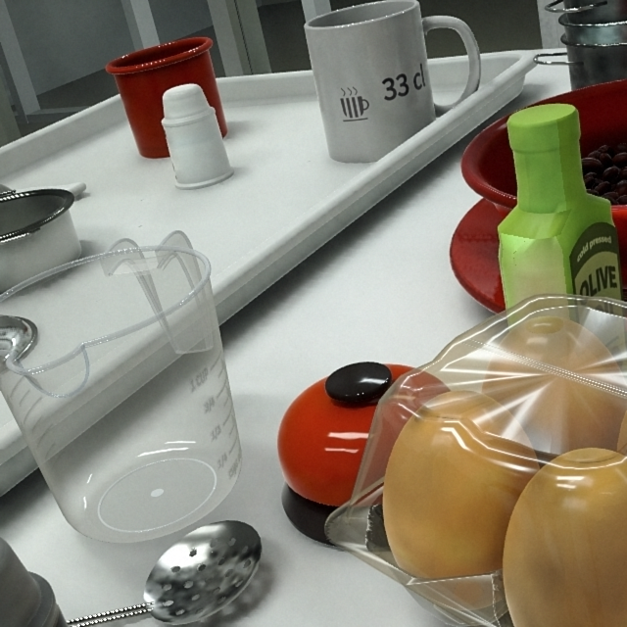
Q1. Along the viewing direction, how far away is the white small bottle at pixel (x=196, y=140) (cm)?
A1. 70.9

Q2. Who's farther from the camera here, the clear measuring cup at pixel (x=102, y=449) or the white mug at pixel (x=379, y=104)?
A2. white mug

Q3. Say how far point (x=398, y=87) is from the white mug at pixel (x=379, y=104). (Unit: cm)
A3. 1.7

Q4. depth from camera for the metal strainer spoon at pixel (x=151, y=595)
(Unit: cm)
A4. 31.9

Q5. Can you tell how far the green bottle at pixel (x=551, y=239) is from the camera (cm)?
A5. 30.3

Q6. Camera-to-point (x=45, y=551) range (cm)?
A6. 35.8

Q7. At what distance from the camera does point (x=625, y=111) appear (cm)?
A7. 50.6

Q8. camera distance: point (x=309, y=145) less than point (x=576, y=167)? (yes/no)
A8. no

